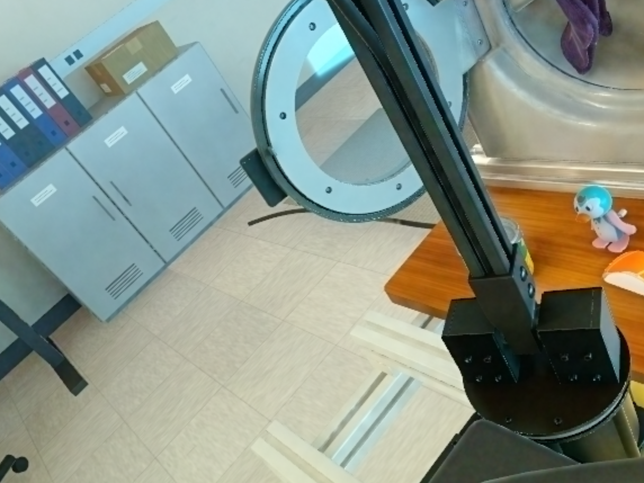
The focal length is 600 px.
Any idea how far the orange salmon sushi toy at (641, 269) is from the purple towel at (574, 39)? about 9.7in
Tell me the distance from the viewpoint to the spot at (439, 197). about 11.4in
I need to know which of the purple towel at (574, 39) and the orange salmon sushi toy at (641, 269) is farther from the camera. the purple towel
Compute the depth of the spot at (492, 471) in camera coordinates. about 4.5in
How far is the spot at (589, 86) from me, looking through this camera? about 24.8in
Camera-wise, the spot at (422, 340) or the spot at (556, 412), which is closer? the spot at (556, 412)
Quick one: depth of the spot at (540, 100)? about 25.5in
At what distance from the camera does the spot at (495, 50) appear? about 25.8in
